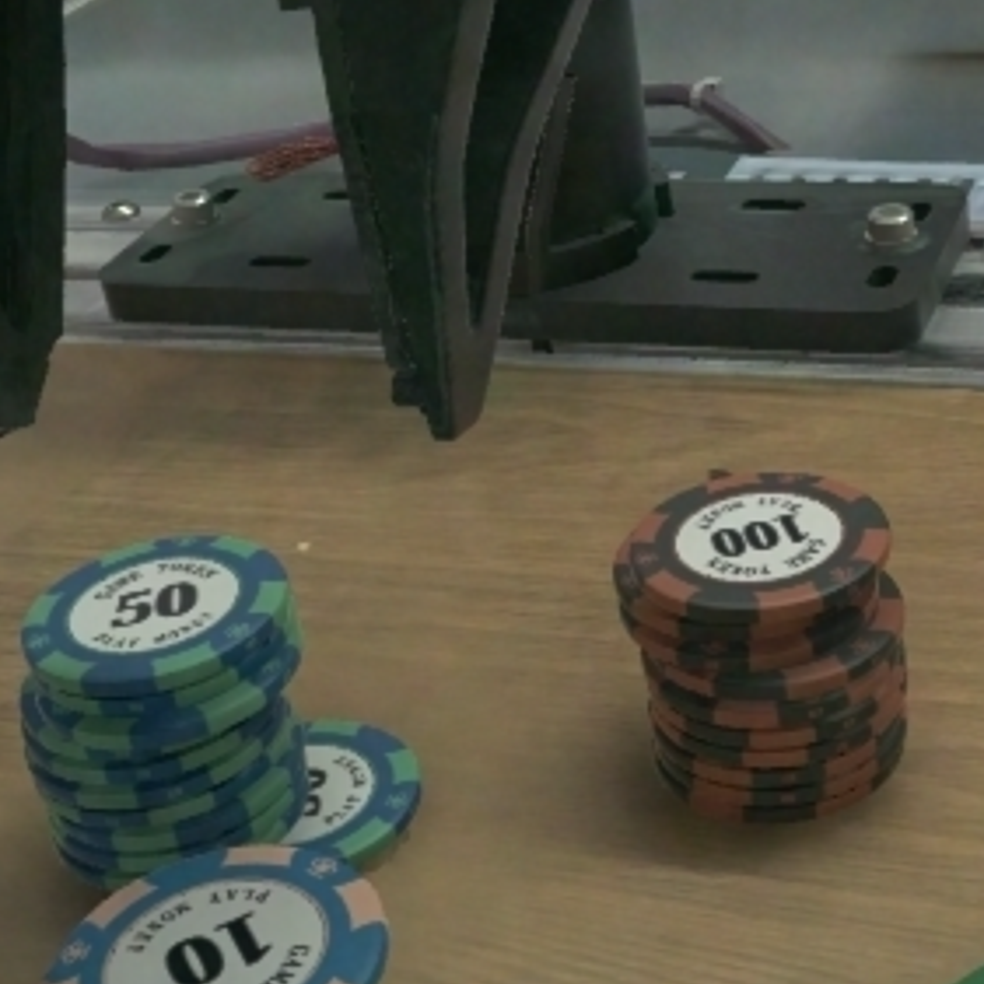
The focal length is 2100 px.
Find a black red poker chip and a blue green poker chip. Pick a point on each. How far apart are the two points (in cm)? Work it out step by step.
Black red poker chip: at (754, 796), depth ≈ 31.2 cm
Blue green poker chip: at (222, 597), depth ≈ 31.2 cm
Difference in the image plane ≈ 8.4 cm
Depth difference = 31.2 - 31.2 = 0.0 cm
Straight-line distance = sqrt(difference in the image plane^2 + depth difference^2) = sqrt(8.4^2 + 0.0^2) = 8.4 cm
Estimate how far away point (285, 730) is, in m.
0.319
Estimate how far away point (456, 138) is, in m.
0.238
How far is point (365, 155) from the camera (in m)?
0.236
